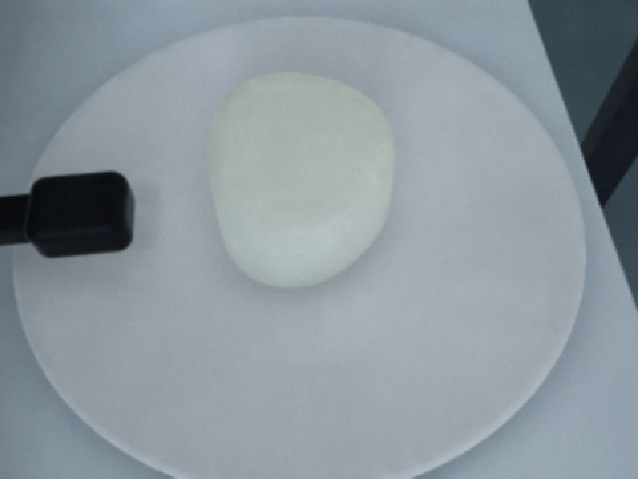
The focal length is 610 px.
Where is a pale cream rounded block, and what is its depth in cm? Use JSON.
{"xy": [290, 216], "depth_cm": 14.6}
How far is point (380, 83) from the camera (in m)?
0.204
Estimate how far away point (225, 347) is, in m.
0.158
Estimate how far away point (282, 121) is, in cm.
16.1
